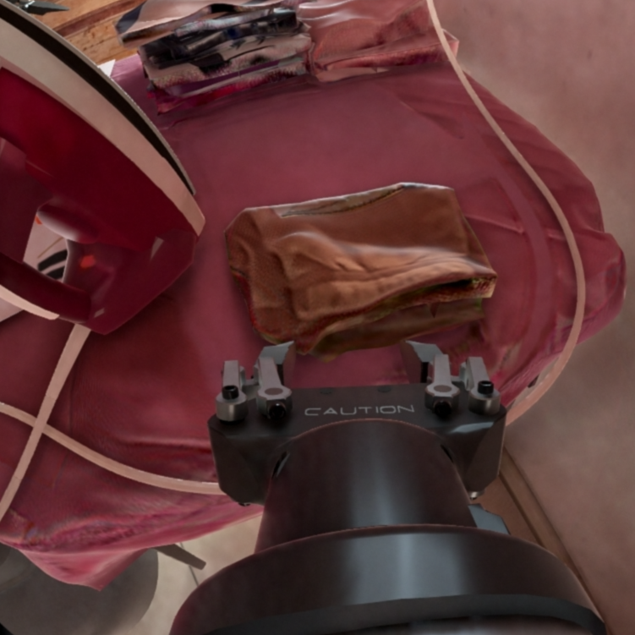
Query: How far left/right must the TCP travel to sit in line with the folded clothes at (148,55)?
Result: I'd say 0.209 m left.
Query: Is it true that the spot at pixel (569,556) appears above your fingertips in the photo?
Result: No.
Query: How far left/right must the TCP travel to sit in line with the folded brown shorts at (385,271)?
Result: I'd say 0.023 m right.
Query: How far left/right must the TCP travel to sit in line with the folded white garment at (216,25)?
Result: I'd say 0.136 m left.
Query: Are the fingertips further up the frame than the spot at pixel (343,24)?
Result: No.
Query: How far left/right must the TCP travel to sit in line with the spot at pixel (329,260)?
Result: I'd say 0.011 m left.
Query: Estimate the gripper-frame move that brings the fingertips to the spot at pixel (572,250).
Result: Shift 0.174 m right, 0.055 m up and 0.056 m forward.
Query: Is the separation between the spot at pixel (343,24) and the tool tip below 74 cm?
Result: Yes.
